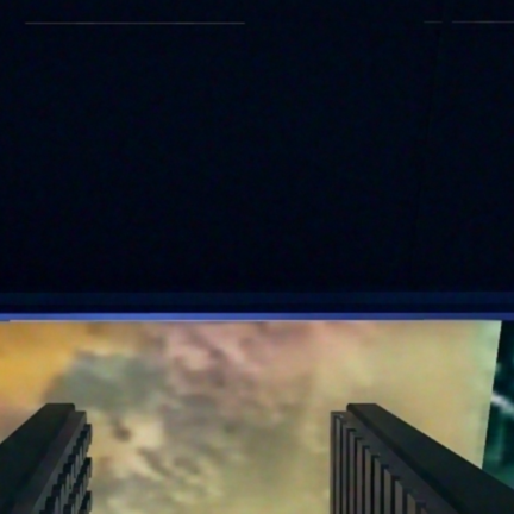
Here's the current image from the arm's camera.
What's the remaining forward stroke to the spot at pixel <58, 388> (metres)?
Around 0.020 metres
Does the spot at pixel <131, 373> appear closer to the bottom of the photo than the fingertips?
No
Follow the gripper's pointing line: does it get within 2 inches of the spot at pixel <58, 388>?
Yes
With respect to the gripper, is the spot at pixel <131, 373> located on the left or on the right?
Left
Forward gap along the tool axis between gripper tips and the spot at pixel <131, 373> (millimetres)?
Around 19 millimetres
